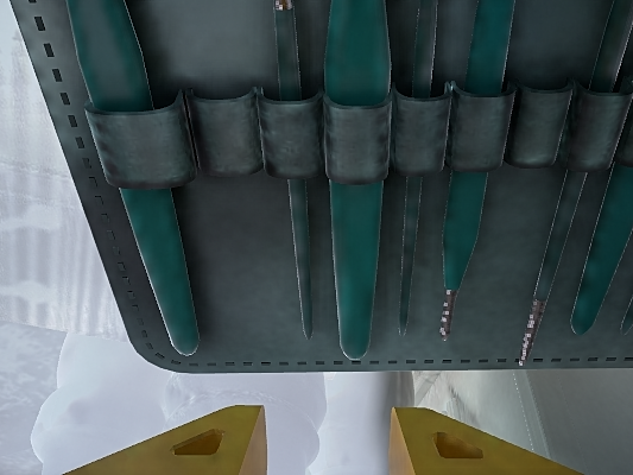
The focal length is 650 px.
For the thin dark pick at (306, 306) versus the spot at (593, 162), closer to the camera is the spot at (593, 162).
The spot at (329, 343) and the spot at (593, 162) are 6.1 centimeters apart.
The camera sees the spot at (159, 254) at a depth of 10.8 centimeters.
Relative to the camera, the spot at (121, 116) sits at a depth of 8.7 centimeters.
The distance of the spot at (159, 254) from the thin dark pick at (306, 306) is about 2.8 centimeters.
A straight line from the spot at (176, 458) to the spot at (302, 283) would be 4.6 centimeters long.
